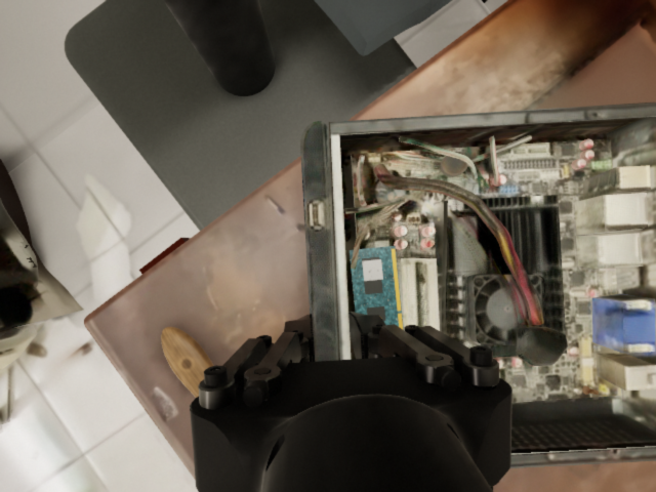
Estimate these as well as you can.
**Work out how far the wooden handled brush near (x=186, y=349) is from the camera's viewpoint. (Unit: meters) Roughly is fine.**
0.27 m

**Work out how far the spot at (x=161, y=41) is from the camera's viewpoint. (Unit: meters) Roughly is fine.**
0.82 m

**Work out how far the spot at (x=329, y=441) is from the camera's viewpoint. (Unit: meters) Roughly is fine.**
0.08 m

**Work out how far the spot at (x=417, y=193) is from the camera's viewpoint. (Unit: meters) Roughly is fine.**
0.27 m

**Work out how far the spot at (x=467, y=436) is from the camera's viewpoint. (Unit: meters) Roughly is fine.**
0.10 m

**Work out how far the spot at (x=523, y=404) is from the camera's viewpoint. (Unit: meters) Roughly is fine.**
0.28 m

